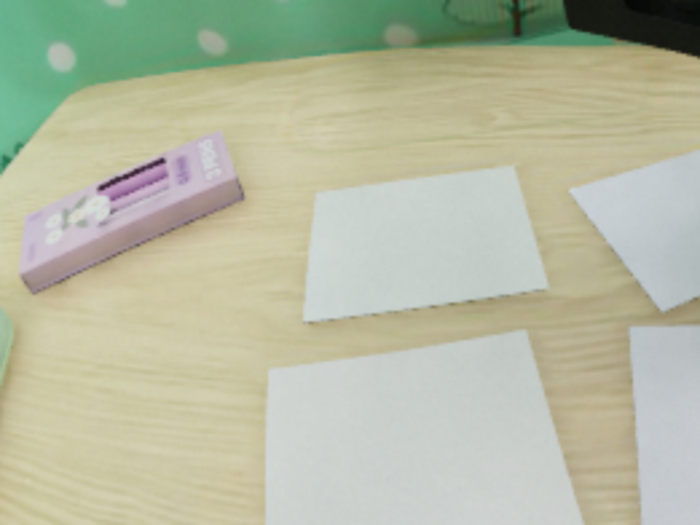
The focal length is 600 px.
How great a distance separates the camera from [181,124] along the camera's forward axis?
42.0 centimetres

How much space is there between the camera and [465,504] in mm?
192

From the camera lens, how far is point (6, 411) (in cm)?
27.0

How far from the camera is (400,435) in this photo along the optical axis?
217mm

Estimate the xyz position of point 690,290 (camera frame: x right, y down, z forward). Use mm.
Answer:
(144, 15, 225)

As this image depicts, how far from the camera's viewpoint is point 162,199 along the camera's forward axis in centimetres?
32.8

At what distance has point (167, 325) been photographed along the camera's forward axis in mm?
286

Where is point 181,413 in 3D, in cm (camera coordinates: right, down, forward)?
(-7.5, 6.4, 24.9)

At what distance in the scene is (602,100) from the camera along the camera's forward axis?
339mm

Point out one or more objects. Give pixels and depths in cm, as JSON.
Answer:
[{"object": "light purple pen box", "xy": [73, 234], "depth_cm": 32.5}]

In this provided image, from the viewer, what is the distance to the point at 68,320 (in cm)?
30.4

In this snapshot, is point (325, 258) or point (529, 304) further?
point (325, 258)

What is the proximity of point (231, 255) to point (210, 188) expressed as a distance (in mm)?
42

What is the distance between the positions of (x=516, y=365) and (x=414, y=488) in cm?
6.4

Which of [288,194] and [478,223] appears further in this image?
[288,194]

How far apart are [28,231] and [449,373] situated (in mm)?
269

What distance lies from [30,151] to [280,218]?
27.4 cm
